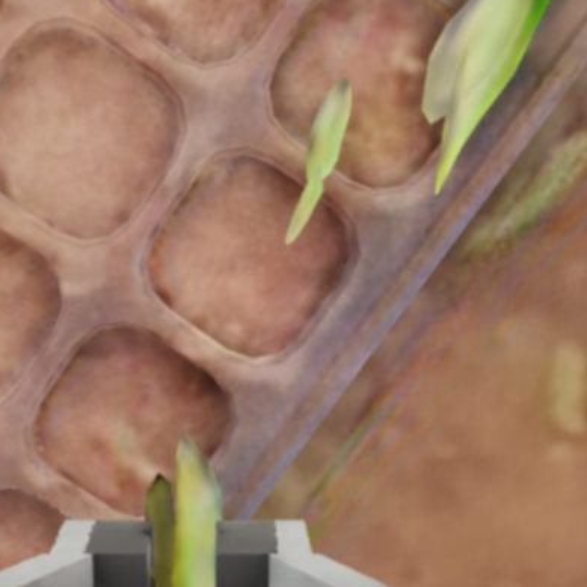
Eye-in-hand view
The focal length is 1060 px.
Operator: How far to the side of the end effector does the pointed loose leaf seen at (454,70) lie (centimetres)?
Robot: Lining my fingers up with the pointed loose leaf seen at (454,70) takes a sideways move of 5.1 cm right.
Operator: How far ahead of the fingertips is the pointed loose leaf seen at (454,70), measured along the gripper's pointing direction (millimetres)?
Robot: The approach depth from the fingertips to the pointed loose leaf seen at (454,70) is about 42 mm.
